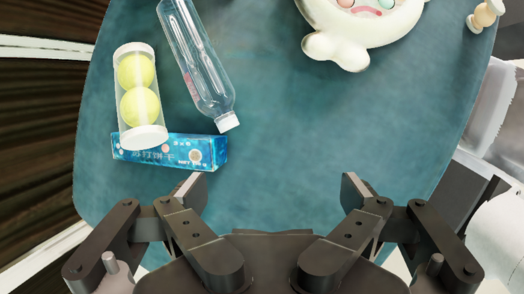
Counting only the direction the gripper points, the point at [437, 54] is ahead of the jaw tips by 18 centimetres.
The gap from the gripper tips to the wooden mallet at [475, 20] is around 39 centimetres.
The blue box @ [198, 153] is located 22 centimetres from the end effector's fingertips.
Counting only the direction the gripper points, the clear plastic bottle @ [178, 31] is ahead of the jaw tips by 18 centimetres.
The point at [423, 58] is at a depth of 31 centimetres.
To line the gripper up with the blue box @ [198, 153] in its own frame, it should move 11 centimetres to the left and 4 centimetres down.
